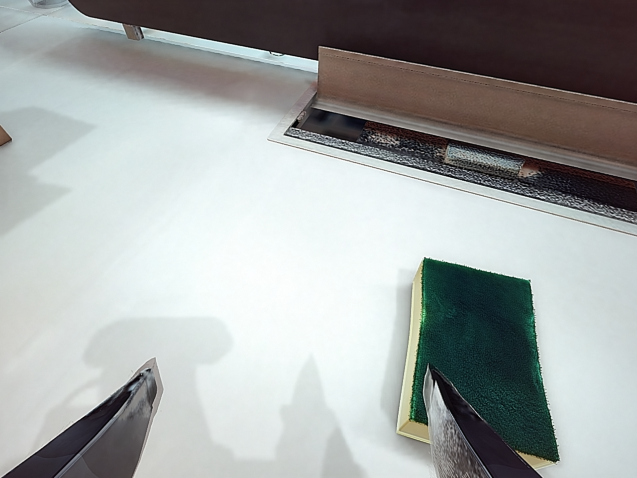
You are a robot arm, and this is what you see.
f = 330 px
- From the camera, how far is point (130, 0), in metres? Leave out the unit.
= 0.453
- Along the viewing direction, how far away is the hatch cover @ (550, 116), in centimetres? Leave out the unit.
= 33.7
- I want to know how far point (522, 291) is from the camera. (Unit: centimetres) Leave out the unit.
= 21.0
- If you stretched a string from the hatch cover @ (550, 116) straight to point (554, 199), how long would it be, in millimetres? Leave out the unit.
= 96
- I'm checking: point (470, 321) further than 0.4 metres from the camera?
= No.
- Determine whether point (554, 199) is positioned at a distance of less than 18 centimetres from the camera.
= No.
